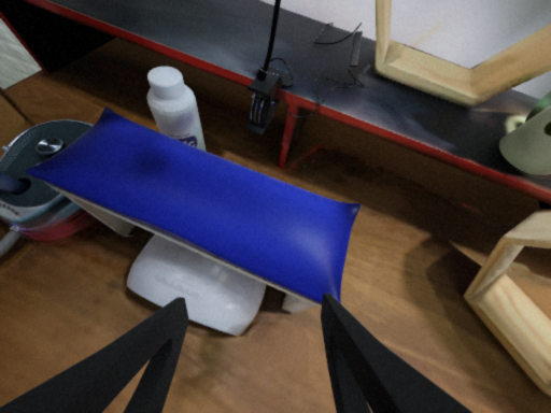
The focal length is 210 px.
In the real scene, the drill handpiece at pixel x=5, y=179 and the polygonal wooden box at pixel x=509, y=314 are separated by 713 mm, point to point.
From the blue cushion stand at pixel x=277, y=219 to the hexagonal shelf at pixel x=467, y=91 it is 384 mm.
Of the blue cushion stand at pixel x=277, y=219 and the black gooseneck lamp at pixel x=267, y=75, the camera is closer to the blue cushion stand.
As the crow flies, the black gooseneck lamp at pixel x=267, y=75 to the surface at x=499, y=66 is 364 mm.
